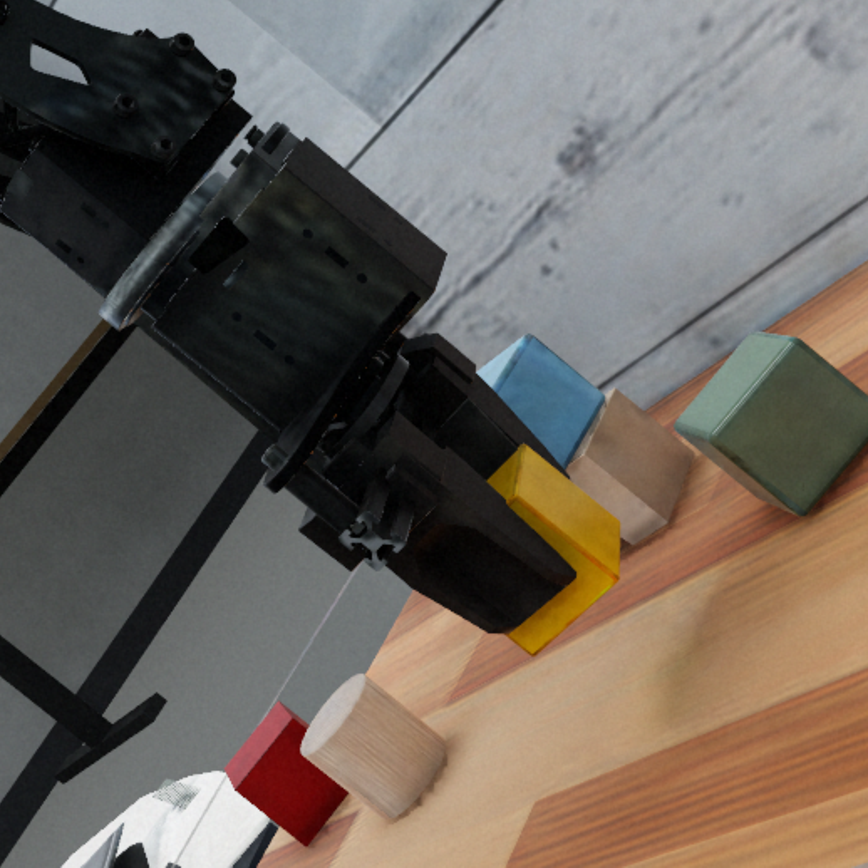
- What does the cylinder measure across, in centimeters? Return JSON.
- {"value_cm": 3.8}
- What's the distance from my viewpoint to the cylinder, in centimeters? Return JSON.
- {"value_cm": 45.9}
- Would you mind estimating how wide the green cube located at (x=793, y=426) is, in centimeters? Return JSON.
- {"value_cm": 3.8}
- Could you estimate how far the yellow cube located at (x=527, y=488) is from the camera, in centimeters? Return JSON.
- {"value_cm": 36.1}
- i need the depth for the green cube located at (x=793, y=426)
(in centimeters) Return JSON.
- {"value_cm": 37.0}
